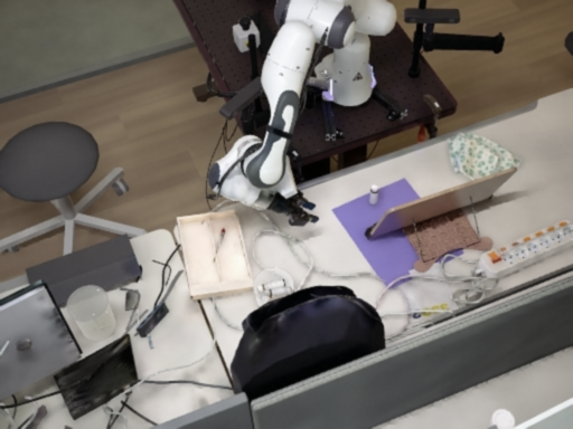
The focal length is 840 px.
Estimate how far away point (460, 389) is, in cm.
217.6
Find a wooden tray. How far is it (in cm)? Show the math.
Position in the image: (236, 265)
Endpoints: (183, 259), (244, 248)
Size in pixels = √((244 − 183)² + (259 − 248)²) = 62 px
Real size ≈ 18.7 cm
Depth = focal length × real size ÷ size in pixels = 840 × 18.7 ÷ 62 = 253.4 cm
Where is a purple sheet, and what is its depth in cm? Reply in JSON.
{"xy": [388, 248], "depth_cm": 246.1}
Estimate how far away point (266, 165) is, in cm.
210.8
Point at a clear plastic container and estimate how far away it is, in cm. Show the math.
Position in the image: (94, 331)
Endpoints: (82, 333), (113, 317)
Size in pixels = √((113 − 82)² + (333 − 317)²) = 35 px
Real size ≈ 9.3 cm
Depth = focal length × real size ÷ size in pixels = 840 × 9.3 ÷ 35 = 223.2 cm
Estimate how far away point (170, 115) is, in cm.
378.2
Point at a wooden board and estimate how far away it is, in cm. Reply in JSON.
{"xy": [435, 215], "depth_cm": 250.1}
